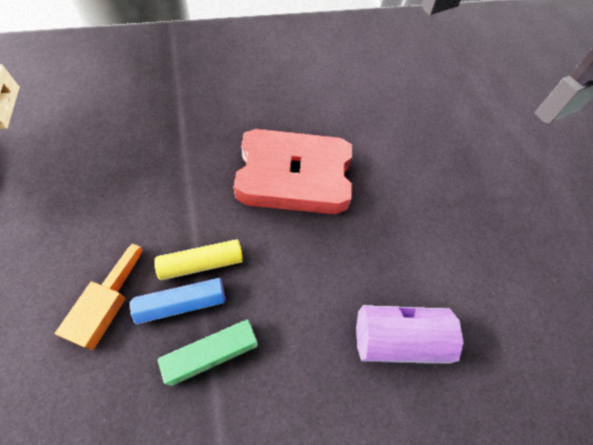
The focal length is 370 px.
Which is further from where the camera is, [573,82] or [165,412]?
[165,412]

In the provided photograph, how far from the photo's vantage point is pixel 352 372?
0.731 ft

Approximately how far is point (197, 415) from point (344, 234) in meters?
0.147

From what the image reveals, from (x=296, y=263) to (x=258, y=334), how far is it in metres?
0.054

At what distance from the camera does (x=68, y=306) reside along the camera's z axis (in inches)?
9.08

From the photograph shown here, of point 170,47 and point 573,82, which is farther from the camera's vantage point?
point 170,47

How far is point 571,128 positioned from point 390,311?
0.264m

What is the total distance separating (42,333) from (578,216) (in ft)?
1.267

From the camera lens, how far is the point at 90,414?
204 mm

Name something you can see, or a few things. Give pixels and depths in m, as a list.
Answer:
- hex peg [153, 311]: 0.218 m
- red notched block [303, 192]: 0.261 m
- square peg [207, 351]: 0.209 m
- round peg [170, 270]: 0.231 m

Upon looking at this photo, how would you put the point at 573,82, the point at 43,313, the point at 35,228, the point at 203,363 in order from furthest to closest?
1. the point at 35,228
2. the point at 43,313
3. the point at 203,363
4. the point at 573,82

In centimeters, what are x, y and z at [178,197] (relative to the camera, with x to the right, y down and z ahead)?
(-8.7, -1.9, 27.2)

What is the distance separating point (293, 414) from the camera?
21.0 centimetres

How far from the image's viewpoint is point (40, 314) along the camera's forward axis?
22.7 cm

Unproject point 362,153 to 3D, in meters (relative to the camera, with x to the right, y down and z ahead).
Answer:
(0.054, -0.056, 0.302)

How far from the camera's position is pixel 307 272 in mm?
251

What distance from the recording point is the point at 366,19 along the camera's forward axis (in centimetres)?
38.5

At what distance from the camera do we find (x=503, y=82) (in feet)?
1.159
